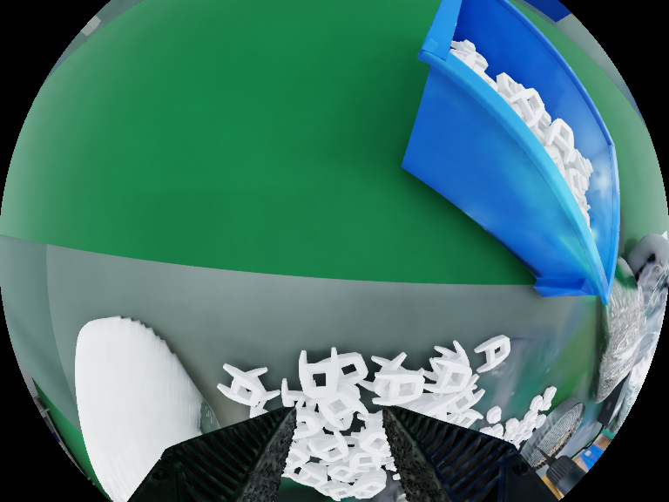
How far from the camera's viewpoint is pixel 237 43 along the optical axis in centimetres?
13.6

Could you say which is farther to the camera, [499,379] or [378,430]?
[499,379]

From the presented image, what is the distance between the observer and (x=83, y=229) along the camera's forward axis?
0.442 feet

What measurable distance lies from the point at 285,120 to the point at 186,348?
17.4cm

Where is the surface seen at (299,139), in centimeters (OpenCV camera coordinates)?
(-2.3, -7.1, 13.5)

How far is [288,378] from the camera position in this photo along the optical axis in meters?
0.135

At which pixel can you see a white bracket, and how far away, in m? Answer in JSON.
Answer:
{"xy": [333, 380], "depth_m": 0.113}

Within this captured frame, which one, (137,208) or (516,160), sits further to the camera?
(137,208)

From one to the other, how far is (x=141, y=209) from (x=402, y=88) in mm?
219

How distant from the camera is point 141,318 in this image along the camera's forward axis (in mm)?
135

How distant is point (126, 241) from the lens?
13.5cm

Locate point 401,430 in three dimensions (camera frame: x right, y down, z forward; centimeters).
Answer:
(2.1, 5.7, 5.5)

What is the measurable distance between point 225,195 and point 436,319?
15.8 cm

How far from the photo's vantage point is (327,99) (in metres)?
0.136

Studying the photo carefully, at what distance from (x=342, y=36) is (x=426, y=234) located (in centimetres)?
17.8

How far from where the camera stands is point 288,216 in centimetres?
13.5

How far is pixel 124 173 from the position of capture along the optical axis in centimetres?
13.5

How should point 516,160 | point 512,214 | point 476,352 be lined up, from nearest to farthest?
1. point 516,160
2. point 512,214
3. point 476,352
